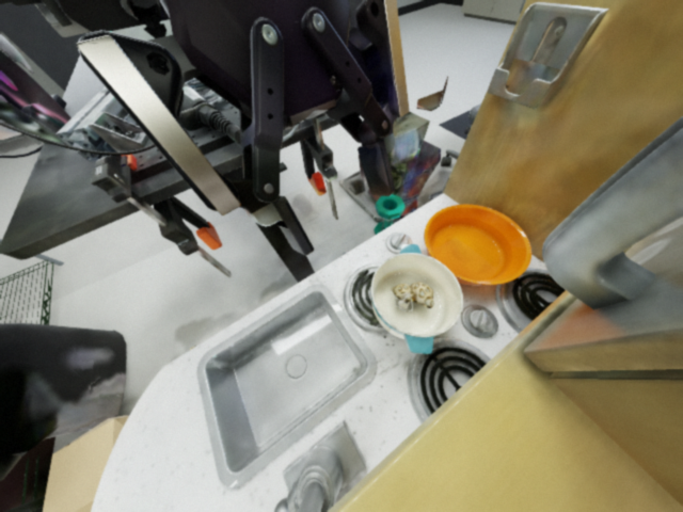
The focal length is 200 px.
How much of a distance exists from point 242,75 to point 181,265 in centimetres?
138.7

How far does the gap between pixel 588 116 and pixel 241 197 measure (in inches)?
15.52

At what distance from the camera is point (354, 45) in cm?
11.8

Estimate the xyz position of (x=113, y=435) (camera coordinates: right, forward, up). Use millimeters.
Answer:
(-705, 620, -557)

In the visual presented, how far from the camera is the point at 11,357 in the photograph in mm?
596

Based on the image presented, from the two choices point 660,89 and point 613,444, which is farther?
point 660,89

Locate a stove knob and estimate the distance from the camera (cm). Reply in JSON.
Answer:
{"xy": [486, 322], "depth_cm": 30.5}

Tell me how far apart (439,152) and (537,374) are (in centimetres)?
117.6

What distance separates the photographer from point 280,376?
1.221 ft

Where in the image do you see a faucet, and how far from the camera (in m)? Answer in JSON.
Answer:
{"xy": [332, 450], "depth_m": 0.243}

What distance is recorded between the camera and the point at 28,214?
264 mm

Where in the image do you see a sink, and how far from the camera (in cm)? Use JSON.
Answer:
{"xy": [274, 373], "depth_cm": 37.5}

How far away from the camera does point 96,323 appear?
101.3 cm

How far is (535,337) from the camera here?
0.09 metres

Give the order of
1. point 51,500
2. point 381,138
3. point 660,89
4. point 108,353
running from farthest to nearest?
1. point 108,353
2. point 51,500
3. point 660,89
4. point 381,138

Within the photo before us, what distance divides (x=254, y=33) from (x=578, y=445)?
19.6cm

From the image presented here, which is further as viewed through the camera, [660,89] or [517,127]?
[517,127]

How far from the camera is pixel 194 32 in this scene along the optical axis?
7.1cm

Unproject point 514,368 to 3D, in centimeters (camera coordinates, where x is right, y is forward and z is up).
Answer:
(7.7, 8.8, -5.0)

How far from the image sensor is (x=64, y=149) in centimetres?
35.2

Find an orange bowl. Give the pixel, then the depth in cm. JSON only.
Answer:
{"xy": [463, 239], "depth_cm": 38.1}
